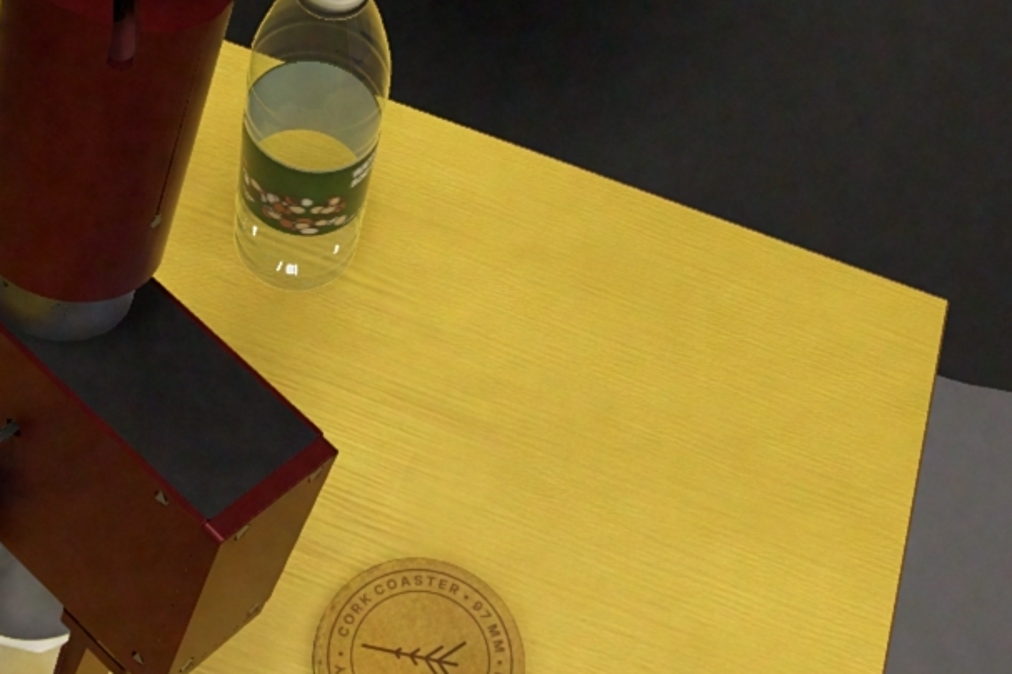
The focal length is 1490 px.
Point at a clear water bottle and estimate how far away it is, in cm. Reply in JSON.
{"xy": [332, 130], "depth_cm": 64.3}
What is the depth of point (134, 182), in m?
0.324
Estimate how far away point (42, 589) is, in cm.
67.4
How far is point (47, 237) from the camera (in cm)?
33.3
